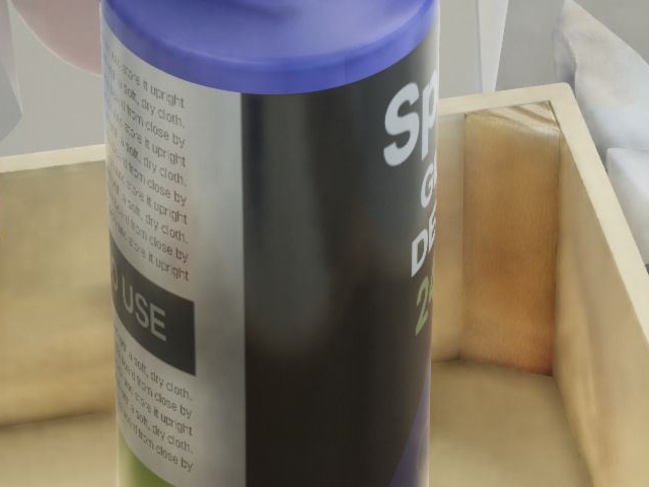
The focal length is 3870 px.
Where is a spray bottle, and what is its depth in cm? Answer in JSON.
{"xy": [236, 249], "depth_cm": 56.6}
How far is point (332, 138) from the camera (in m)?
0.556
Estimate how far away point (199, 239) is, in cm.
56.8
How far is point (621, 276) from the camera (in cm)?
63.2
